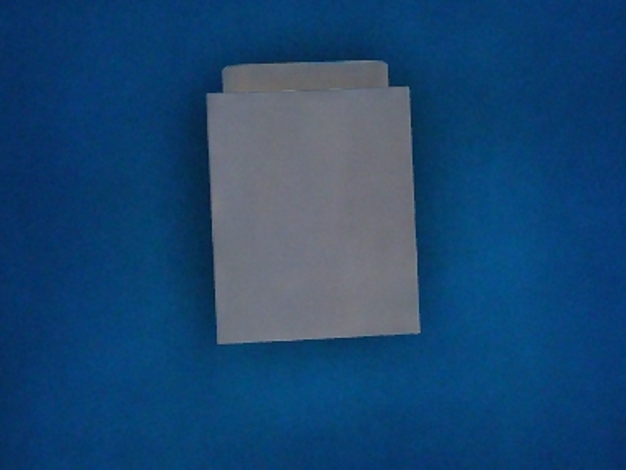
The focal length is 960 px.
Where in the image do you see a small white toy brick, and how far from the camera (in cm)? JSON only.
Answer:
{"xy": [299, 141], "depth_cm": 14.8}

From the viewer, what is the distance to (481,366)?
166 mm

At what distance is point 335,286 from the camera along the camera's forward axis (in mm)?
148

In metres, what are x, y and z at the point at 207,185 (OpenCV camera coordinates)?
(-0.018, -0.008, 0.163)

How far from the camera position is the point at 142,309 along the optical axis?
0.162 meters

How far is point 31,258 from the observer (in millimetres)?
161

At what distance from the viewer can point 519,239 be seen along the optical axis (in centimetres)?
16.6

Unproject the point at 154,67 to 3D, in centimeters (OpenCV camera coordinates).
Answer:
(-2.7, -2.8, 16.2)

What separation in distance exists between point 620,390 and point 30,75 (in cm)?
11.5

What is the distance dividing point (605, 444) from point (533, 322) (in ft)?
0.082

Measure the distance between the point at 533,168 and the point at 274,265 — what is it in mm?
50

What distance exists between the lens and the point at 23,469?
0.161 metres

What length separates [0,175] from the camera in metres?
0.161

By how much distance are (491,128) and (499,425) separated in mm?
52

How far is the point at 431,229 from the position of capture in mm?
165
